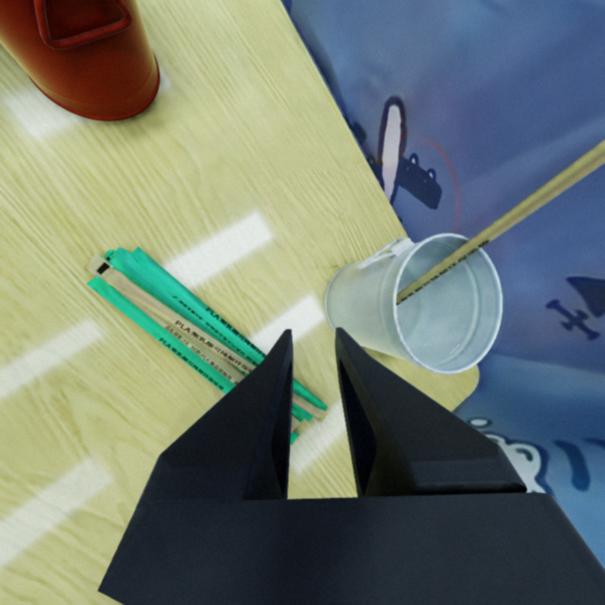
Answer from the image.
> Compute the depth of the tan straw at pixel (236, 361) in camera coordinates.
222 millimeters
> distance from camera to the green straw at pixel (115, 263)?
198 millimeters
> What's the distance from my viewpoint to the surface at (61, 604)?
192 millimeters
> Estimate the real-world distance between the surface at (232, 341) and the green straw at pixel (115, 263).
117 millimeters
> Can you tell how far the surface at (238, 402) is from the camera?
60 millimeters
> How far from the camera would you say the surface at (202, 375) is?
219 millimeters
